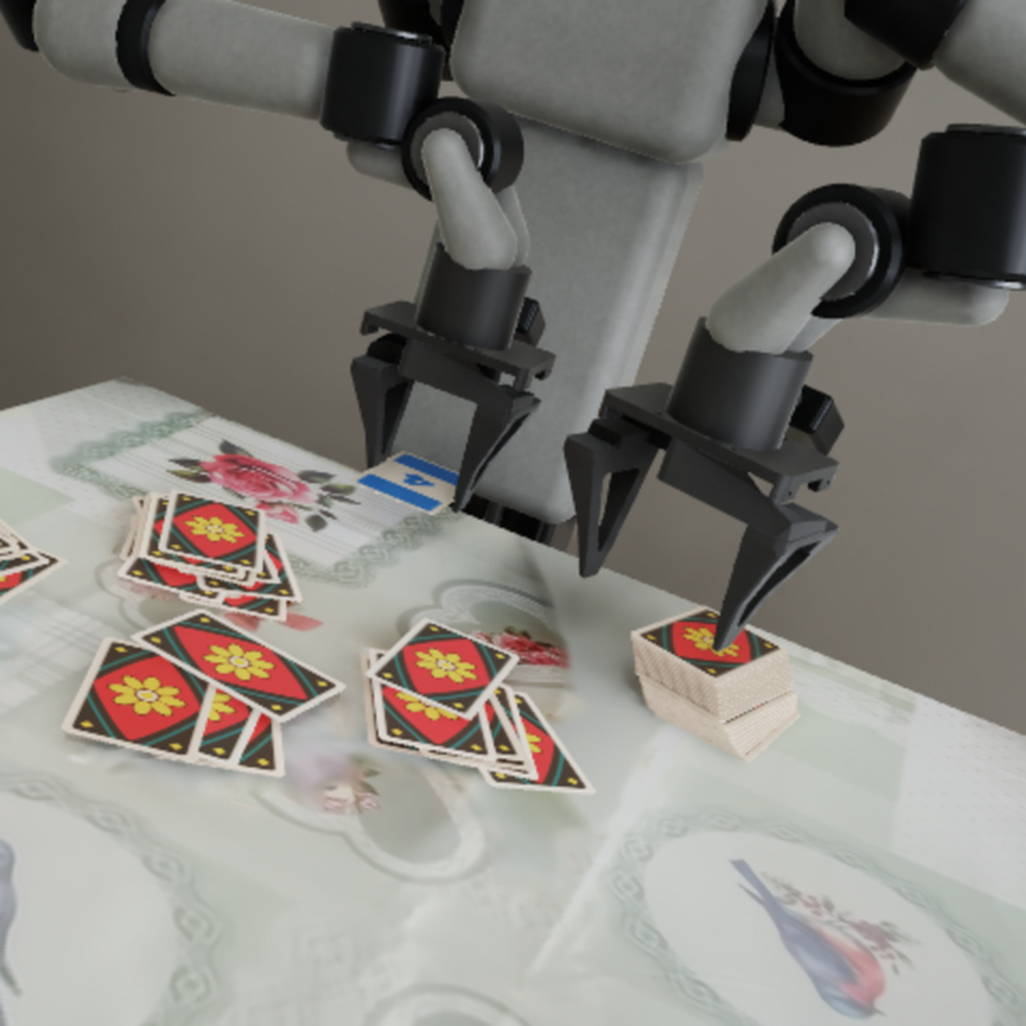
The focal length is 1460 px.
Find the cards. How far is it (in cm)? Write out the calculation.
Pixel: (178, 725)
Opposite edges: (85, 679), (241, 752)
Size in pixels = sqrt((241 - 85)^2 + (752 - 679)^2) = 172 px
Physical size: about 7.4 cm
Depth = focal length * physical size / size in pixels = 1460 * 7.4 / 172 = 62.8 cm
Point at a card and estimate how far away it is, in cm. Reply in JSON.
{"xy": [407, 475], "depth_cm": 87.2}
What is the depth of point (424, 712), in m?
0.663
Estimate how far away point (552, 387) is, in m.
1.062
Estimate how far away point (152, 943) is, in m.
0.478
